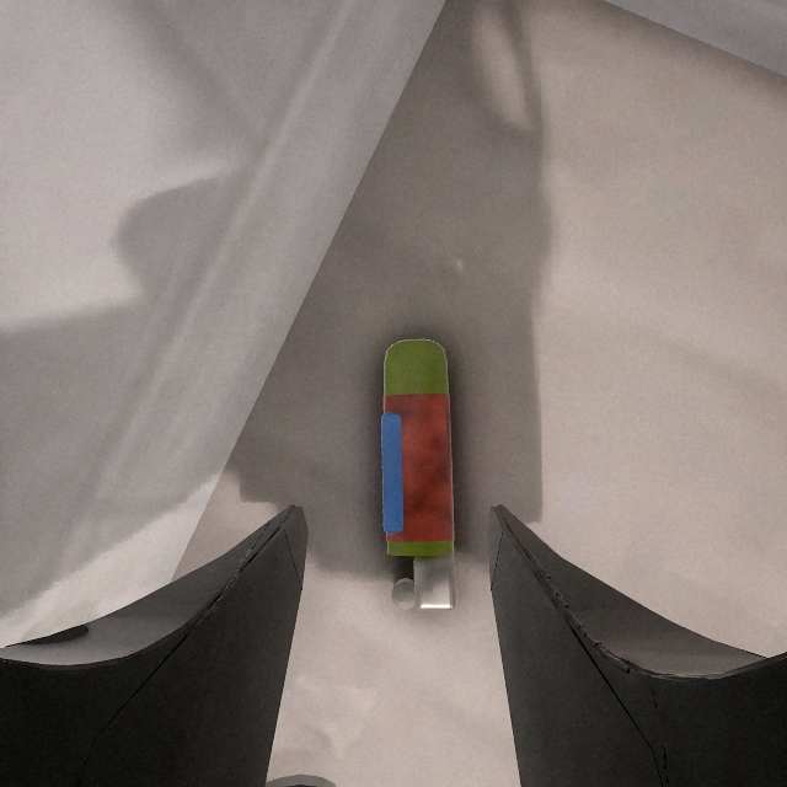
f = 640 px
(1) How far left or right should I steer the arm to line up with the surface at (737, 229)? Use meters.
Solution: 0.103 meters right, roughly.
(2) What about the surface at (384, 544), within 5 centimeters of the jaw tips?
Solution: No.
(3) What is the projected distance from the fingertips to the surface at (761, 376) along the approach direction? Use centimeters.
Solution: 5.9 centimeters or so.
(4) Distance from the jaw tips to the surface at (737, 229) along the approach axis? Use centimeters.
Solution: It's 9.5 centimeters.
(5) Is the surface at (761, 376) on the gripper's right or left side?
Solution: That's right.
